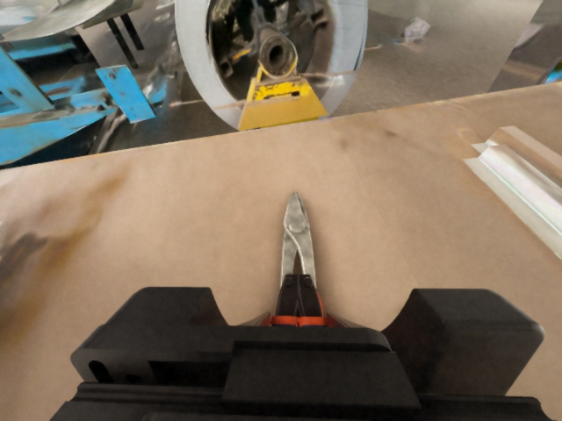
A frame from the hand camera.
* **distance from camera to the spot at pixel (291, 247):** 18.4 centimeters
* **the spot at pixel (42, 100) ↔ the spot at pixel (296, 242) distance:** 94.8 centimeters
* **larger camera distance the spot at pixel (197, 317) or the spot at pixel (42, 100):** the spot at pixel (42, 100)
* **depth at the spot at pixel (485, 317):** 4.0 centimeters
